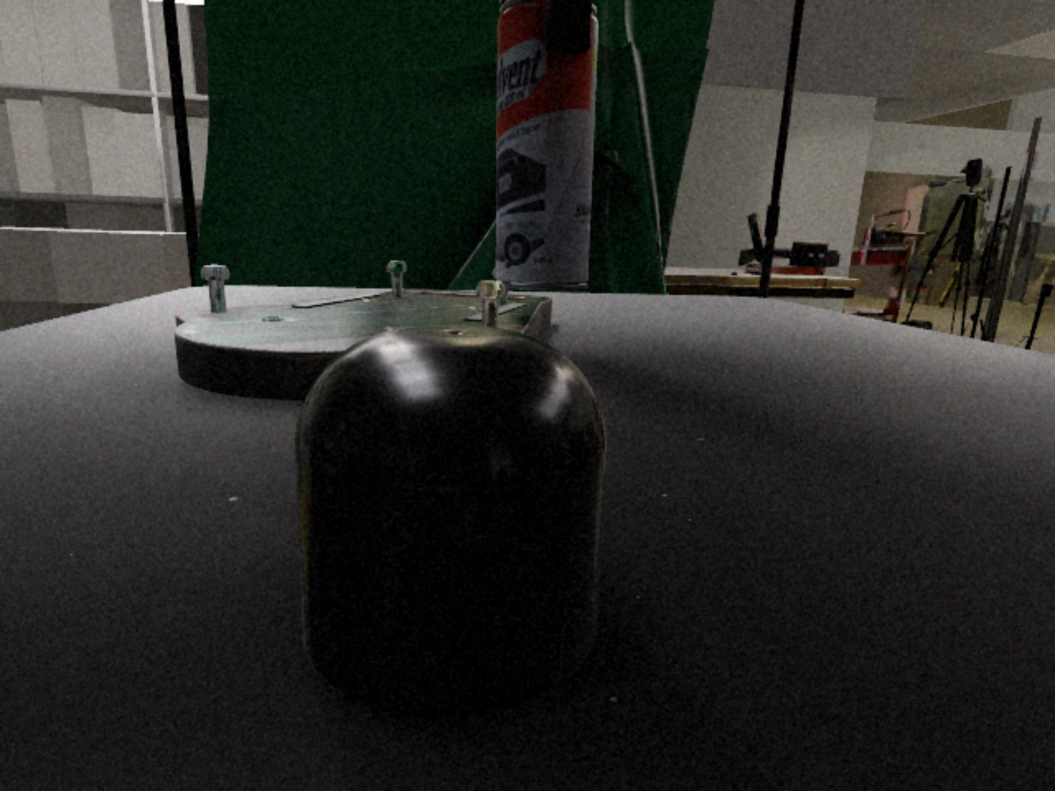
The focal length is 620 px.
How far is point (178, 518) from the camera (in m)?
0.147
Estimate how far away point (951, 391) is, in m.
0.307
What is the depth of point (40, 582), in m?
0.119
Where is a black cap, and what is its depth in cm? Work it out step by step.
Position in the image: (501, 427)
Edges: (450, 325), (450, 718)
Span in the image = 718 - 325 = 393 px
True span ≈ 5.8 cm
Depth = focal length * true span / span in the image = 620 * 5.8 / 393 = 9.2 cm
